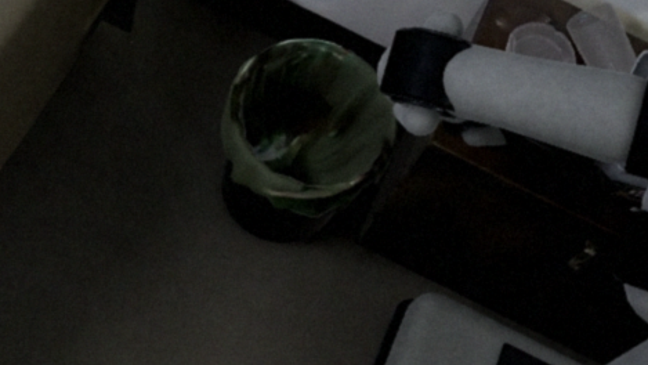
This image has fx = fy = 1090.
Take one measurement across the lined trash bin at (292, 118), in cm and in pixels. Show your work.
True size ~ 25.0 cm
Edges: (230, 88), (388, 166)
Size in pixels = sqrt((388 - 230)**2 + (166 - 88)**2) = 176 px
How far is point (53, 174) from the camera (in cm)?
168.6
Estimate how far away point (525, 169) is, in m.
1.411
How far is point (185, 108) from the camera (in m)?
1.809
